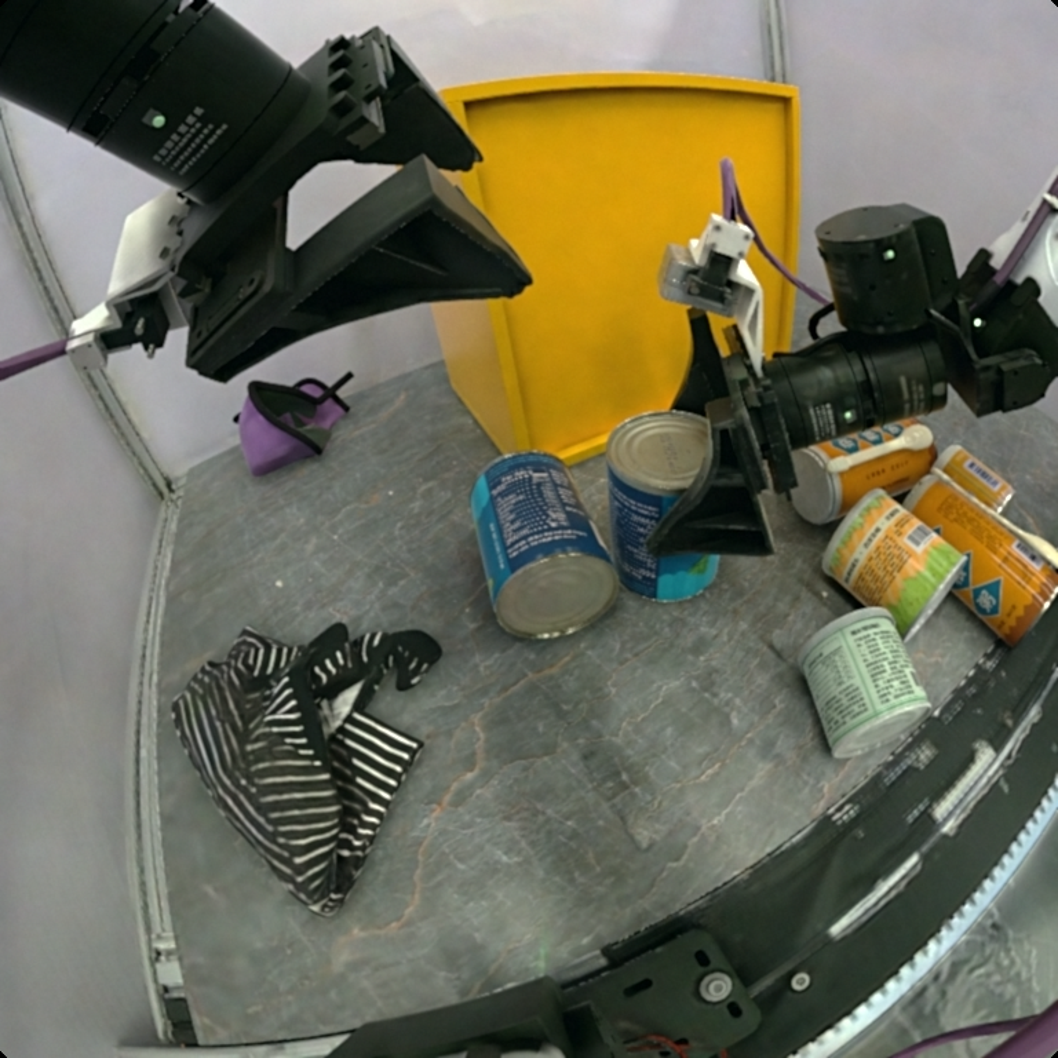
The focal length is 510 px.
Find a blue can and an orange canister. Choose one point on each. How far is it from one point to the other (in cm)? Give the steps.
Blue can: pixel (542, 542), depth ≈ 31.2 cm
Orange canister: pixel (1010, 586), depth ≈ 24.7 cm
Gap across the image ≈ 33.5 cm
Depth gap = 31.2 - 24.7 = 6.5 cm
Distance = sqrt(gap across the image^2 + depth gap^2) = sqrt(33.5^2 + 6.5^2) = 34.1 cm
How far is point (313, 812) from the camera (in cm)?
24.7
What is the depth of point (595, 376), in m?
0.457
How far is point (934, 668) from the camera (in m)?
0.280
